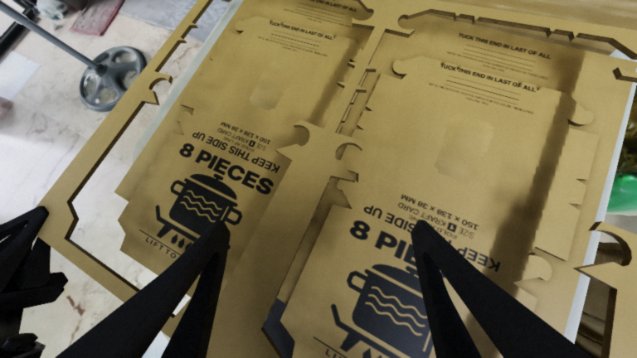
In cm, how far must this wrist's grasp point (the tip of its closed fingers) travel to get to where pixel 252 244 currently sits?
9.3

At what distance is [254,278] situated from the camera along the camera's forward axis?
6.75 inches

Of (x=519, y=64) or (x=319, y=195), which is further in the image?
(x=519, y=64)

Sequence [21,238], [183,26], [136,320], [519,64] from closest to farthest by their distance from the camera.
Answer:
[136,320]
[21,238]
[519,64]
[183,26]

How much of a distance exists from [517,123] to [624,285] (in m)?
0.16

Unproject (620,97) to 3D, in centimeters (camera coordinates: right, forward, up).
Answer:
(32.3, 22.5, 8.7)

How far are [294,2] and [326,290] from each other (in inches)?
15.94

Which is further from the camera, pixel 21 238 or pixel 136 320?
pixel 21 238

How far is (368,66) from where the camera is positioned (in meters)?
0.22

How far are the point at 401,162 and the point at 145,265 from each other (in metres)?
0.32

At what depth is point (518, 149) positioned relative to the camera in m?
0.22

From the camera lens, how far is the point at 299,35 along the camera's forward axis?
0.30 m

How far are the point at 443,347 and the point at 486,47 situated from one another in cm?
32.9

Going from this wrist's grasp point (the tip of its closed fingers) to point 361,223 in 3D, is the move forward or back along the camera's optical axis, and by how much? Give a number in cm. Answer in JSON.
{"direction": "forward", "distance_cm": 11.4}

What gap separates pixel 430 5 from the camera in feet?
0.76

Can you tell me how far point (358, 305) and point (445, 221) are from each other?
0.400 ft

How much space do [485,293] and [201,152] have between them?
0.30 metres

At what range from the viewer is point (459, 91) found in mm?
248

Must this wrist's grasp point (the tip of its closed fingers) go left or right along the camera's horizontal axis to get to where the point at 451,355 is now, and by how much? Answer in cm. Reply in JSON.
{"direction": "right", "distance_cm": 5.5}

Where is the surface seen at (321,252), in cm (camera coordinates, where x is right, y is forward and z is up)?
(0.3, 22.6, -7.9)

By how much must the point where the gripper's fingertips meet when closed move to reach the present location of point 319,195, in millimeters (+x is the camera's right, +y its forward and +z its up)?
(0, 71, 11)

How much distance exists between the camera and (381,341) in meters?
0.20

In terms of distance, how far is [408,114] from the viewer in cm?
25.0

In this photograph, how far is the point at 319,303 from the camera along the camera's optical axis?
0.21 metres

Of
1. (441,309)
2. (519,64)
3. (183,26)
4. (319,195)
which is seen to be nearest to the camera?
(441,309)

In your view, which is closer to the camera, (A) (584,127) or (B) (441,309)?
(B) (441,309)

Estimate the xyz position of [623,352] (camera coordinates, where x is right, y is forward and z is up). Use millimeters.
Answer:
(185, 128, -106)
